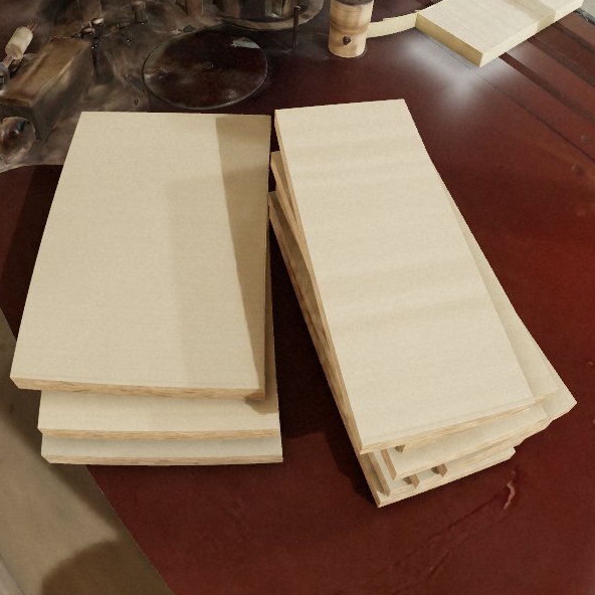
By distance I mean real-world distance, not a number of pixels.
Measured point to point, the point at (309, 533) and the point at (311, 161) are 27.1 centimetres apart.
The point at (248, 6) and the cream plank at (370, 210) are 43.5 centimetres apart.
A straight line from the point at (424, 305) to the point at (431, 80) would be 40.2 centimetres long.
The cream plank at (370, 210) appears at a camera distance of 44.8 centimetres.
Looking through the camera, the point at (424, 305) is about 40.8 centimetres away.
